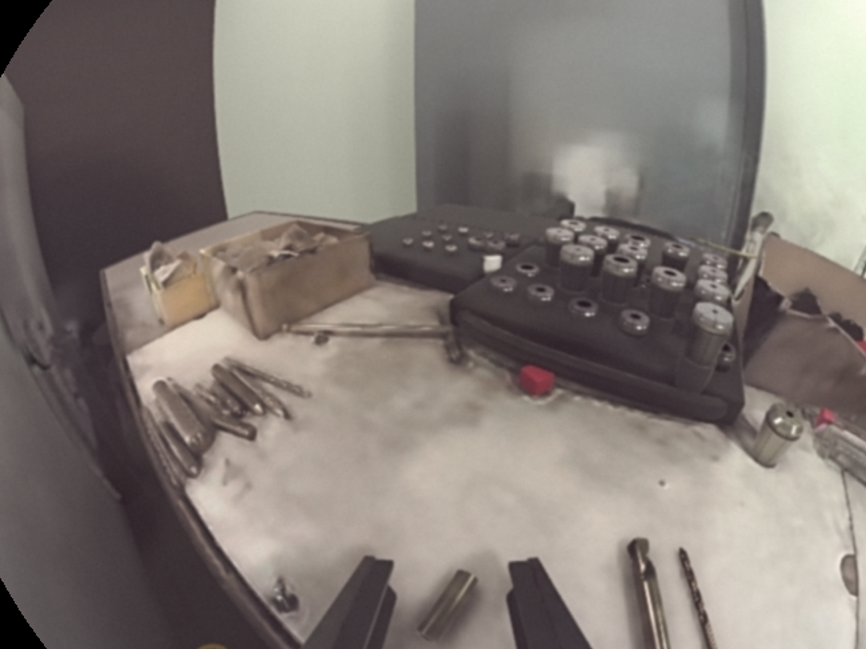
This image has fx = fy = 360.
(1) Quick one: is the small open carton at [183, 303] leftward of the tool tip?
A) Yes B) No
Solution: A)
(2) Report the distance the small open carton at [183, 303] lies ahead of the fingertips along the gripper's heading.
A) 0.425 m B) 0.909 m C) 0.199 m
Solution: C)
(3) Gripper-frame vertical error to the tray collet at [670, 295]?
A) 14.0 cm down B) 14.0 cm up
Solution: B)
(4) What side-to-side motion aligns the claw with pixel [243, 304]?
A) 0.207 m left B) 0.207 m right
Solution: A)
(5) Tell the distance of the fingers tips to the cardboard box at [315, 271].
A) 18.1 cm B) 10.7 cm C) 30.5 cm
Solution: C)
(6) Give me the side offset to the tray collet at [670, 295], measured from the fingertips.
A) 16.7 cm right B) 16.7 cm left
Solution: A)
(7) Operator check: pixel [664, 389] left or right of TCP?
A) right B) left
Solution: A)
